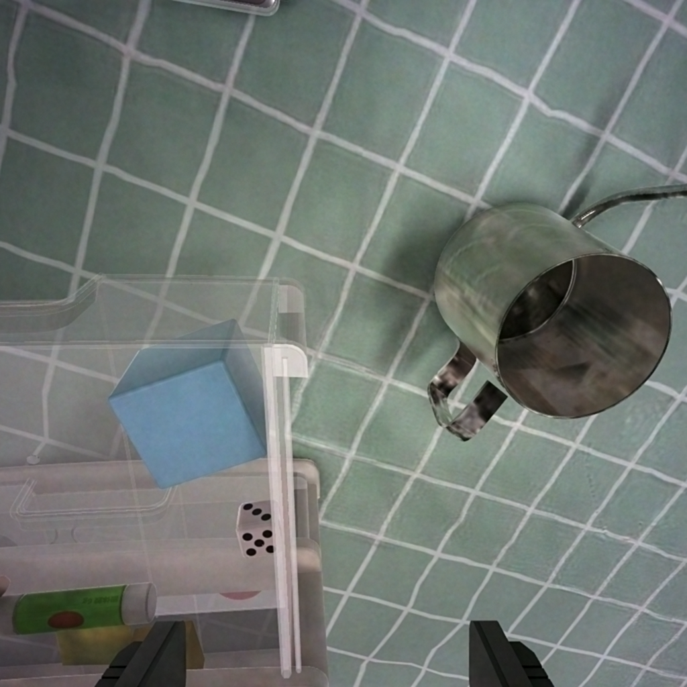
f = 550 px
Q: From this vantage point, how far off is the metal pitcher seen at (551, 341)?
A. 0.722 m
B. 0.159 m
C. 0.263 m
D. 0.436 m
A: C. 0.263 m
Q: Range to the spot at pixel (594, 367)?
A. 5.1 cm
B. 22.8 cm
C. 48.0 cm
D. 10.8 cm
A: B. 22.8 cm
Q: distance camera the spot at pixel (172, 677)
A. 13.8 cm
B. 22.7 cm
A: A. 13.8 cm
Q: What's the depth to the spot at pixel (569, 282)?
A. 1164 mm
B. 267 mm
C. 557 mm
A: B. 267 mm
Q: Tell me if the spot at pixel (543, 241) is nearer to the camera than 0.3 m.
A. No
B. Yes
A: B. Yes
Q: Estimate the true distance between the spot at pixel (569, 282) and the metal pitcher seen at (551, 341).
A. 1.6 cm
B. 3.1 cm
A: B. 3.1 cm
